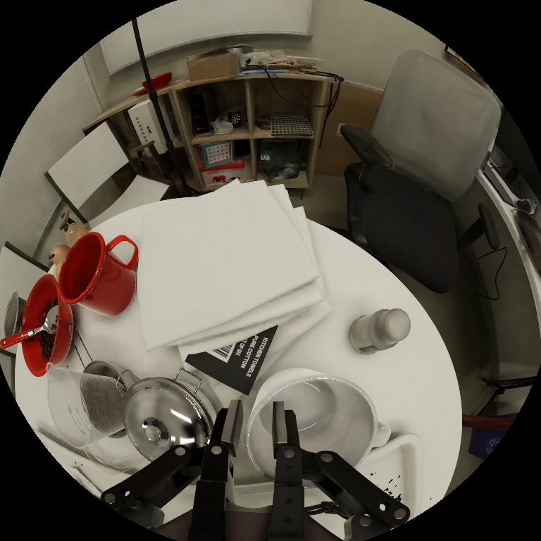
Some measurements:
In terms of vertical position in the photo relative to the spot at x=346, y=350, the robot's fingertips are further down.
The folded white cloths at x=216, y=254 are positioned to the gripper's left.
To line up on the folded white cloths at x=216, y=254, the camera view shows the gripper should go up.
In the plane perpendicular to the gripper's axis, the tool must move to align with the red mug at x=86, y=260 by 0.241 m to the left and 0.097 m up.
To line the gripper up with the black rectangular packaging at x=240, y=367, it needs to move 0.016 m to the left.
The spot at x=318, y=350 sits 0.101 m from the gripper's fingertips.
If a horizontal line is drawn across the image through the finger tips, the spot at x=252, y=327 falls above it.
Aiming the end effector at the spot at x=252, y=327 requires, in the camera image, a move up.
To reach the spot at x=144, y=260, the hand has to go left.
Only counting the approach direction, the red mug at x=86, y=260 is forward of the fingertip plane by 0.089 m.
